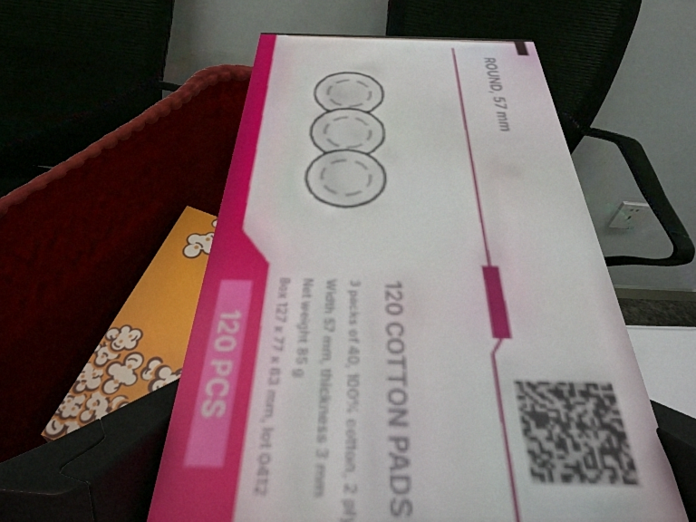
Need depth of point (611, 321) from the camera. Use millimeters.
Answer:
approximately 85 millimetres
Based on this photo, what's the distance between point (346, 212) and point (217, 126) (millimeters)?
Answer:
approximately 312 millimetres
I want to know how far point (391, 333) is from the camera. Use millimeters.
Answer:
approximately 83 millimetres
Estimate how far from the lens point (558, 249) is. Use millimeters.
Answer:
approximately 94 millimetres
